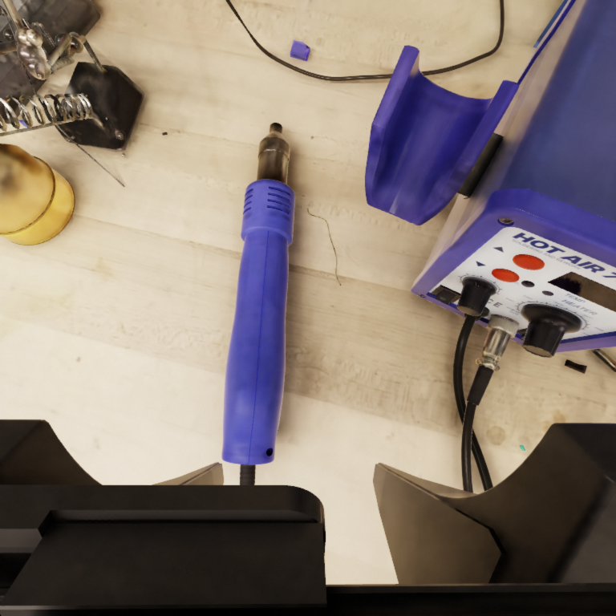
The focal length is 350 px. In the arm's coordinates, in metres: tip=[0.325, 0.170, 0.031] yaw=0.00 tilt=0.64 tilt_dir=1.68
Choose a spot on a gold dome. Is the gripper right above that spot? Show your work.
Gold dome: at (62, 191)
Spot straight below the gripper: (309, 434)
Offset right in the picture ≈ -0.195 m
Offset up in the picture ≈ 0.179 m
Picture right, in the arm's axes = (cos(yaw), sin(yaw)) = (cos(0.00), sin(0.00)) = (1.000, 0.000)
Picture up, in the arm's axes = (-sin(yaw), cos(yaw)) = (0.000, 1.000)
Move = offset right × picture right + offset up × picture up = -0.195 × (1.000, 0.000) + 0.179 × (0.000, 1.000) = (-0.195, 0.179) m
Goal = tip + move = (0.325, 0.170) + (-0.195, 0.179) = (0.130, 0.349) m
Length of the move = √((-0.195)² + 0.179²) = 0.265 m
Lined up (within 0.02 m)? 0.265 ≥ 0.02, so no
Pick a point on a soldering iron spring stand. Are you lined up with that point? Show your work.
Soldering iron spring stand: at (80, 119)
Spot straight below the gripper: (309, 434)
Offset right in the picture ≈ -0.165 m
Offset up in the picture ≈ 0.219 m
Picture right, in the arm's axes = (cos(yaw), sin(yaw)) = (cos(0.00), sin(0.00)) = (1.000, 0.000)
Picture up, in the arm's axes = (-sin(yaw), cos(yaw)) = (0.000, 1.000)
Move = offset right × picture right + offset up × picture up = -0.165 × (1.000, 0.000) + 0.219 × (0.000, 1.000) = (-0.165, 0.219) m
Goal = tip + move = (0.325, 0.170) + (-0.165, 0.219) = (0.160, 0.389) m
Length of the move = √((-0.165)² + 0.219²) = 0.274 m
Lined up (within 0.02 m)? 0.274 ≥ 0.02, so no
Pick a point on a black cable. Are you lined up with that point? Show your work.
Black cable: at (461, 350)
Spot straight below the gripper: (309, 434)
Offset right in the picture ≈ 0.098 m
Offset up in the picture ≈ 0.058 m
Picture right, in the arm's axes = (cos(yaw), sin(yaw)) = (cos(0.00), sin(0.00)) = (1.000, 0.000)
Picture up, in the arm's axes = (-sin(yaw), cos(yaw)) = (0.000, 1.000)
Move = offset right × picture right + offset up × picture up = 0.098 × (1.000, 0.000) + 0.058 × (0.000, 1.000) = (0.098, 0.058) m
Goal = tip + move = (0.325, 0.170) + (0.098, 0.058) = (0.423, 0.228) m
Length of the move = √(0.098² + 0.058²) = 0.114 m
Lined up (within 0.02 m)? 0.114 ≥ 0.02, so no
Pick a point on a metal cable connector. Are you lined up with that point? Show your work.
Metal cable connector: at (496, 330)
Spot straight below the gripper: (309, 434)
Offset right in the picture ≈ 0.117 m
Offset up in the picture ≈ 0.070 m
Picture right, in the arm's axes = (cos(yaw), sin(yaw)) = (cos(0.00), sin(0.00)) = (1.000, 0.000)
Picture up, in the arm's axes = (-sin(yaw), cos(yaw)) = (0.000, 1.000)
Move = offset right × picture right + offset up × picture up = 0.117 × (1.000, 0.000) + 0.070 × (0.000, 1.000) = (0.117, 0.070) m
Goal = tip + move = (0.325, 0.170) + (0.117, 0.070) = (0.442, 0.240) m
Length of the move = √(0.117² + 0.070²) = 0.136 m
Lined up (within 0.02 m)? 0.136 ≥ 0.02, so no
